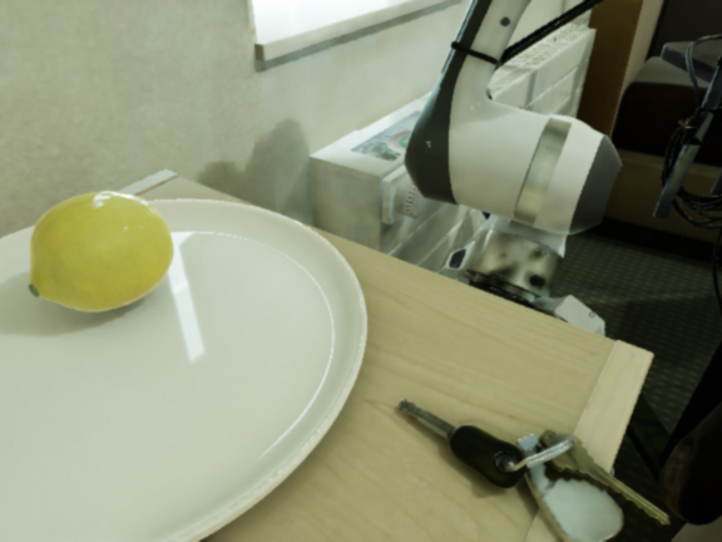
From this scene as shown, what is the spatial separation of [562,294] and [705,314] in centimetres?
35.4

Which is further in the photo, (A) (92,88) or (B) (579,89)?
(B) (579,89)

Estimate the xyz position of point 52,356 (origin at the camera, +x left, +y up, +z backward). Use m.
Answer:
(0.160, -0.044, -0.272)

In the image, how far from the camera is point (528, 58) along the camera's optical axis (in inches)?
47.29

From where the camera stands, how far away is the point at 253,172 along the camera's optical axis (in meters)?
0.701

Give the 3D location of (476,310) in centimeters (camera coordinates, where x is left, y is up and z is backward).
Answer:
(-6.7, -2.3, -31.0)

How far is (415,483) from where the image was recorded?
0.725 feet

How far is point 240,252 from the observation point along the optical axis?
1.143 feet

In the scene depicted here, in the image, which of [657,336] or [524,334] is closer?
[524,334]

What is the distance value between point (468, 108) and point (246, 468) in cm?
35.0

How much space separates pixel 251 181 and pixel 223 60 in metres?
0.158

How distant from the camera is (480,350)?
0.284 meters

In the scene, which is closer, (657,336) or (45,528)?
(45,528)

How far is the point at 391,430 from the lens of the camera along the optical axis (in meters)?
0.242

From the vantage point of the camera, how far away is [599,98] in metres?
1.493

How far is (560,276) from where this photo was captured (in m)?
1.559

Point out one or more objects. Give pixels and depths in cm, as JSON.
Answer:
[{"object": "keys", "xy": [572, 507], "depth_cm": 20.6}, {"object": "yellow lemon", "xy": [122, 255], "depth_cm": 26.9}]

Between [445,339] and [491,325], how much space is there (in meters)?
0.029
